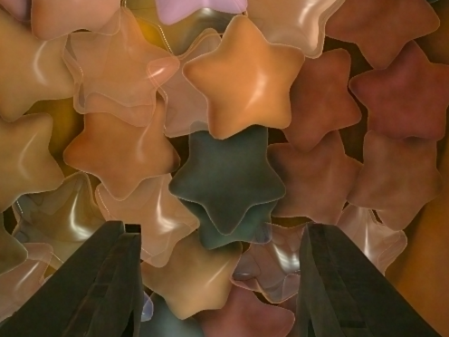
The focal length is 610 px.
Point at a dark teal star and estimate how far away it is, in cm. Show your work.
Position in the image: (241, 174)
Edges: (172, 194), (270, 165)
Span in the image = √((270 - 172)² + (194 - 165)²) = 102 px
Real span ≈ 1.9 cm
Depth = focal length · real span / span in the image = 610 · 1.9 / 102 = 11.4 cm
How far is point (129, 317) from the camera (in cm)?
8.9
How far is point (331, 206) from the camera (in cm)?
11.7
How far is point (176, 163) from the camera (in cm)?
11.6
